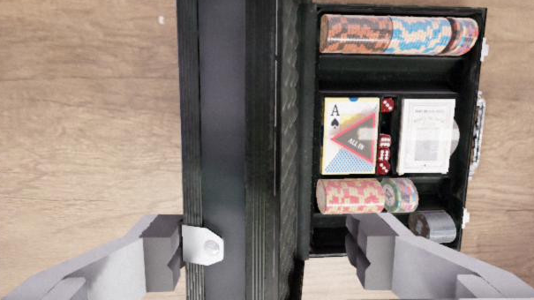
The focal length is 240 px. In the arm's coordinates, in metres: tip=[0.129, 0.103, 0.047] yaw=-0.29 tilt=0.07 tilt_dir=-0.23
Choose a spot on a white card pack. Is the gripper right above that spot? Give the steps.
White card pack: at (407, 117)
Where the gripper would land: (262, 198)
Gap right in the image ≈ 0.184 m
Gap up in the image ≈ 0.024 m
Image right, in the arm's axes = (cos(yaw), sin(yaw)) = (cos(-0.29), sin(-0.29)) = (0.958, -0.286)
Image up, in the arm's axes = (-sin(yaw), cos(yaw)) = (0.286, 0.958)
Move = gap right · image right + gap up · image up = 0.184 · (0.958, -0.286) + 0.024 · (0.286, 0.958) = (0.183, -0.030) m
New position = tip + move = (0.129, 0.103) + (0.183, -0.030) = (0.312, 0.073) m
Length of the move = √(0.183² + (-0.030)²) = 0.185 m
Lined up (within 0.02 m)? 0.185 ≥ 0.02, so no
